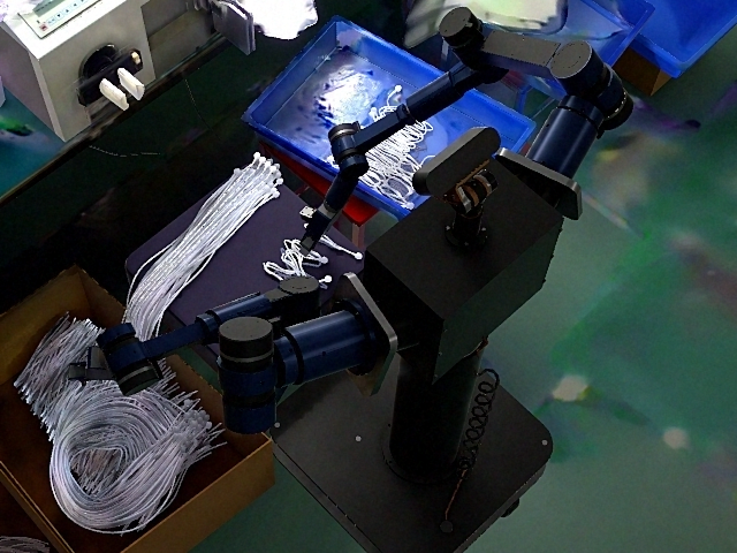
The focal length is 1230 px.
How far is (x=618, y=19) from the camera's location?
3534 millimetres

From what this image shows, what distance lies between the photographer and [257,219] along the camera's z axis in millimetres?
2916

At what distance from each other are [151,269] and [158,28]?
1.780 feet

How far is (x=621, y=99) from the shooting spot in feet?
7.334

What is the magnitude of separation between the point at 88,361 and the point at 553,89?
5.663 feet

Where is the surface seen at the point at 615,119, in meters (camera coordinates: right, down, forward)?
(0.450, -0.287, 2.250)

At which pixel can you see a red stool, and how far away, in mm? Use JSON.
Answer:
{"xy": [309, 182], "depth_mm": 3050}

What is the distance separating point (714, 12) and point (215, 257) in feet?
5.792

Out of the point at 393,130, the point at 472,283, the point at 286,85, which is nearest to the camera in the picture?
the point at 472,283

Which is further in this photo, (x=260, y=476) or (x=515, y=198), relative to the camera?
(x=260, y=476)

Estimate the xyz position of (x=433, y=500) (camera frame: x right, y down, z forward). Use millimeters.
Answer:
(146, 503, 2771)

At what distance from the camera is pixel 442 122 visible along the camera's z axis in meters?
3.146

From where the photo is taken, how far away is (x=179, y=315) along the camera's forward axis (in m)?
2.785

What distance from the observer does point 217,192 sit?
2942 millimetres

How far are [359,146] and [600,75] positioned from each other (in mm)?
582

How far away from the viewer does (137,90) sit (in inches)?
101.86

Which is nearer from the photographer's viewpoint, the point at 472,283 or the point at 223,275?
the point at 472,283

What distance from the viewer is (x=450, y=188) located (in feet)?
6.188
